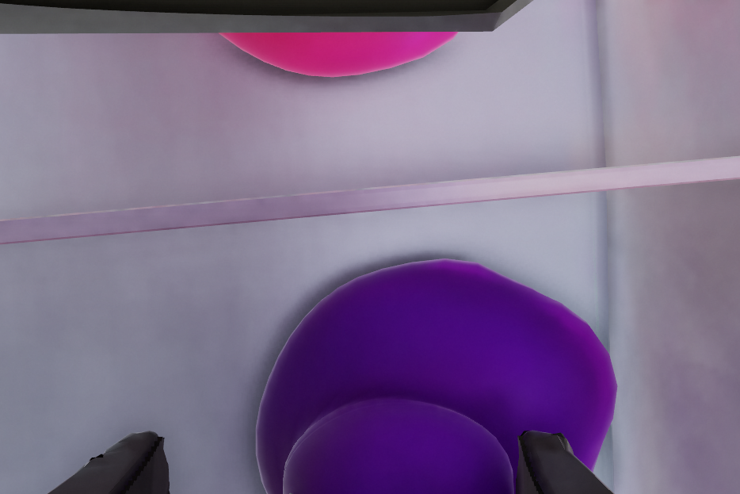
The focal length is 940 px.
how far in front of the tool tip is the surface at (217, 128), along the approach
about 2.0 inches

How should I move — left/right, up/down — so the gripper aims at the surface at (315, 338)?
0.2 inches left, 0.1 inches up

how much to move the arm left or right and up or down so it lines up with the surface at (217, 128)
0.8 inches left, 0.9 inches up

